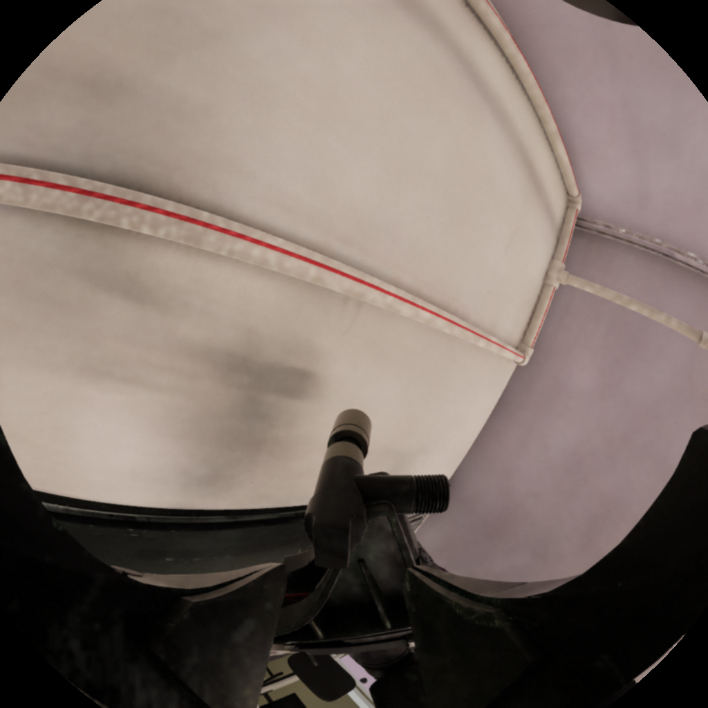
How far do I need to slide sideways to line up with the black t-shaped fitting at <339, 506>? From here, 3 mm to the left.
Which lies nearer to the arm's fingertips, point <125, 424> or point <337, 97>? Point <125, 424> is the closer one.
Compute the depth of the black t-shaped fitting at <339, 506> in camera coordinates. About 108 mm from the camera.
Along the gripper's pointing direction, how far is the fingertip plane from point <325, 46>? Approx. 91 mm.
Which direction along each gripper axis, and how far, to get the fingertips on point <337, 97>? Go 9 mm to the left, 249 mm up and 111 mm forward.
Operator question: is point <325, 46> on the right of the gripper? nope
